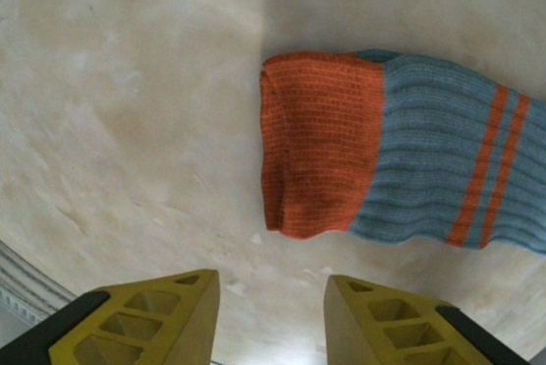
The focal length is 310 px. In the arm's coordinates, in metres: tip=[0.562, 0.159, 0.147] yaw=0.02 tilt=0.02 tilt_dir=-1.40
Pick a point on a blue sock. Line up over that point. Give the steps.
Blue sock: pixel (504, 184)
Where the gripper would land: (275, 192)
Offset right in the image ≈ 0.124 m
Offset up in the image ≈ 0.009 m
Image right, in the arm's axes = (cos(yaw), sin(yaw)) = (cos(0.02), sin(0.02)) = (1.000, 0.020)
Image up, in the arm's axes = (-sin(yaw), cos(yaw)) = (-0.020, 1.000)
Move = offset right × image right + offset up × image up = 0.124 × (1.000, 0.020) + 0.009 × (-0.020, 1.000) = (0.124, 0.011) m
Target = tip + move = (0.562, 0.159) + (0.124, 0.011) = (0.686, 0.170) m
Length of the move = √(0.124² + 0.011²) = 0.124 m
Already lined up (within 0.02 m)? 0.124 ≥ 0.02, so no
